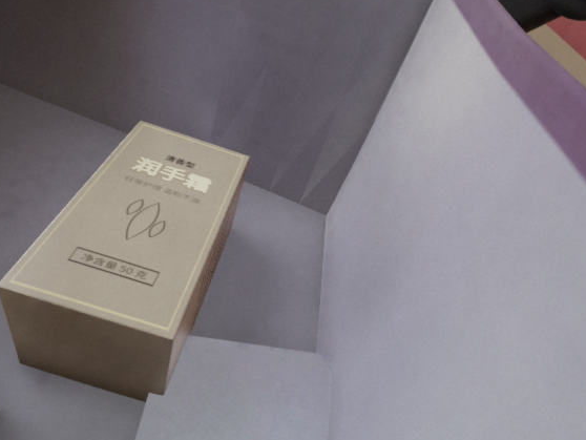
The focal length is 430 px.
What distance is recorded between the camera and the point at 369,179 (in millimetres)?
191

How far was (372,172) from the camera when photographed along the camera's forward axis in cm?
19.0

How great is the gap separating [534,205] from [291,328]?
0.389 feet

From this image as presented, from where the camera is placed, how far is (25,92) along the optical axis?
0.242 meters

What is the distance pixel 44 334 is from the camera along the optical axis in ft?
0.406

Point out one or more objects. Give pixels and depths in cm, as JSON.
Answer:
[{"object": "beige box", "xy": [158, 252], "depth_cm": 13.5}]

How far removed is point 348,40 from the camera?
19.4 cm

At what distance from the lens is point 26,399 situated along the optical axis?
0.435 ft

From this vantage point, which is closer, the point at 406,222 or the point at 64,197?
the point at 406,222

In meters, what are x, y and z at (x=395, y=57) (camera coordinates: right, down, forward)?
(0.044, -0.070, 0.188)

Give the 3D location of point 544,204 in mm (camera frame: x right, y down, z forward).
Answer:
(49, -3, 85)

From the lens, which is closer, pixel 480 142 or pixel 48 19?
pixel 480 142

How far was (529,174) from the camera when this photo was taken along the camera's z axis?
0.093m

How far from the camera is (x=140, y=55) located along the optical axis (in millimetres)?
223

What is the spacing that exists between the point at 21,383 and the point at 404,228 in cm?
13.4

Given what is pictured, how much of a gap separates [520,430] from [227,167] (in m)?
0.136

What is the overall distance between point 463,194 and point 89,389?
0.132 metres

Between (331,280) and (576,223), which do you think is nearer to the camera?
(576,223)
